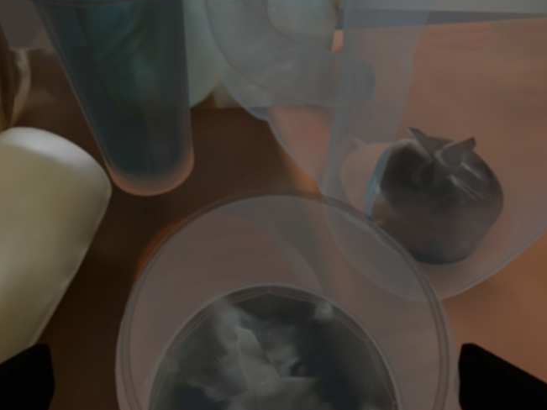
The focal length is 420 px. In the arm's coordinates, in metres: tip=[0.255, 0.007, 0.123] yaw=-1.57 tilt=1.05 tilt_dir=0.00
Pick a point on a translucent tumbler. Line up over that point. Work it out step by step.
Translucent tumbler: at (118, 50)
Going straight down, the gripper lands at: (256, 403)
Gap right in the image ≈ -0.056 m
Gap up in the image ≈ 0.113 m
Image right, in the arm's axes = (cos(yaw), sin(yaw)) = (cos(-1.57), sin(-1.57)) = (0.001, -1.000)
Image up, in the arm's axes = (-sin(yaw), cos(yaw)) = (1.000, 0.001)
Move = gap right × image right + gap up × image up = -0.056 × (0.001, -1.000) + 0.113 × (1.000, 0.001) = (0.113, 0.056) m
New position = tip + move = (0.255, 0.007) + (0.113, 0.056) = (0.368, 0.063) m
Length of the move = √(0.113² + 0.056²) = 0.126 m
Lined up before moving (within 0.02 m)? 0.126 ≥ 0.02, so no
